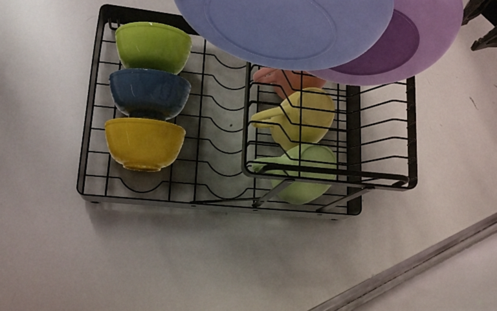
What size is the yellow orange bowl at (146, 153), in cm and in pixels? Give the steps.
Real size: about 10.0 cm
Edges: (106, 142), (181, 147)
Size in the image = sqrt((181 - 106)^2 + (147 - 142)^2) = 75 px
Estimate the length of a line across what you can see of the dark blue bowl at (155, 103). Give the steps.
Real size: about 10.7 cm
Edges: (110, 90), (187, 98)
Size in the image = sqrt((187 - 110)^2 + (98 - 90)^2) = 77 px
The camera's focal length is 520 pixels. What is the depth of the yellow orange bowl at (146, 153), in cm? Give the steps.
Depth = focal length * real size / size in the image = 520 * 10.0 / 75 = 69.3 cm
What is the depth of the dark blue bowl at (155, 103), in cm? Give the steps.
Depth = focal length * real size / size in the image = 520 * 10.7 / 77 = 72.3 cm
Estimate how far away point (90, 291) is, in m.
0.726
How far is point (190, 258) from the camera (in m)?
0.763
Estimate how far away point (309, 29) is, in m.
0.434
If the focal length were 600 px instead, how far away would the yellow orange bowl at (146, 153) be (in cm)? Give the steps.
Depth = focal length * real size / size in the image = 600 * 10.0 / 75 = 80.0 cm
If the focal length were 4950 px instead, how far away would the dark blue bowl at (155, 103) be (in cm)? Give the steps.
Depth = focal length * real size / size in the image = 4950 * 10.7 / 77 = 687.9 cm
